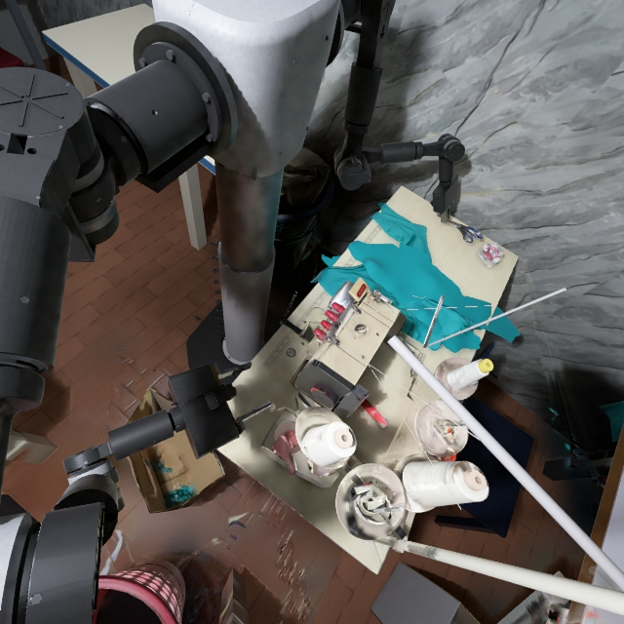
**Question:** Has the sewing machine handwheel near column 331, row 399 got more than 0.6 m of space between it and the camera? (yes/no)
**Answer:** yes

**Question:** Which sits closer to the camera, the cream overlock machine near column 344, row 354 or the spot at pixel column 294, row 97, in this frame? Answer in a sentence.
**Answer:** Measured from the camera, the closer of the cream overlock machine near column 344, row 354 and the spot at pixel column 294, row 97 is the spot at pixel column 294, row 97.

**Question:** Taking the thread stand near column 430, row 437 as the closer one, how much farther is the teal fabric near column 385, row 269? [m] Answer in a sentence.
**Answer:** Relative to the camera, the teal fabric near column 385, row 269 is deeper than the thread stand near column 430, row 437 by 0.426 m.

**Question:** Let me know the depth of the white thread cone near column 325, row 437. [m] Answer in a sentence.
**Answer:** The estimated depth of the white thread cone near column 325, row 437 from the camera is 0.541 m.

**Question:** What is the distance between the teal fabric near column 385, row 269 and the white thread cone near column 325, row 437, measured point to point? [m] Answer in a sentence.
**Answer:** A straight line from the teal fabric near column 385, row 269 to the white thread cone near column 325, row 437 would be 0.769 m long.

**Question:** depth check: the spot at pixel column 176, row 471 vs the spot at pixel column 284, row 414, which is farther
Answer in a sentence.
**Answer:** Of the two, the spot at pixel column 176, row 471 and the spot at pixel column 284, row 414, the farther is the spot at pixel column 176, row 471.

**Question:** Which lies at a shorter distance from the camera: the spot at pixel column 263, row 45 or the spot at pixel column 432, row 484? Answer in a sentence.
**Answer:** Measured from the camera, the closer of the spot at pixel column 263, row 45 and the spot at pixel column 432, row 484 is the spot at pixel column 263, row 45.

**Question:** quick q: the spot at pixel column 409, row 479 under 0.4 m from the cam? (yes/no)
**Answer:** no

